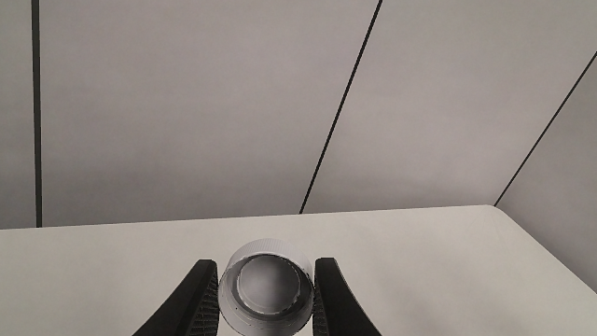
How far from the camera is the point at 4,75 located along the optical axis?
451mm

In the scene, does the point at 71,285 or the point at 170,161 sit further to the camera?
the point at 170,161

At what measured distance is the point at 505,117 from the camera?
748 mm

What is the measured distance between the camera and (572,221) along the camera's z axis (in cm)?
74.5

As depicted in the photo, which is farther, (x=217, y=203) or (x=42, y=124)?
(x=217, y=203)

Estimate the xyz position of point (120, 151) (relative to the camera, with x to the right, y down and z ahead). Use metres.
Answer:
(-0.230, -0.021, 0.558)

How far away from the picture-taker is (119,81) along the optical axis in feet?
1.66

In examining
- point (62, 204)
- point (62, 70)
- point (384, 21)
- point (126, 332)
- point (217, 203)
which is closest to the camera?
point (126, 332)

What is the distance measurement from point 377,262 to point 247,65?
0.32 m

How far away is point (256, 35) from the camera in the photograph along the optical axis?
54.4cm

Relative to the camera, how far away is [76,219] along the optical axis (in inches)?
23.20

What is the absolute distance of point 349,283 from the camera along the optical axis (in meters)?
0.55

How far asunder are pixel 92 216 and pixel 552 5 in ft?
2.42

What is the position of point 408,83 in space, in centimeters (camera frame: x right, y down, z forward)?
(17.2, -13.2, 67.3)

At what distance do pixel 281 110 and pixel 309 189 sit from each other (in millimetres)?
180

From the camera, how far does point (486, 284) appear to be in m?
0.64

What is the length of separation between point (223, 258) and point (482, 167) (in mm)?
531

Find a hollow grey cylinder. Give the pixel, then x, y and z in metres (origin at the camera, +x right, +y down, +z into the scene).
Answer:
(267, 281), at (-0.010, 0.038, 0.143)
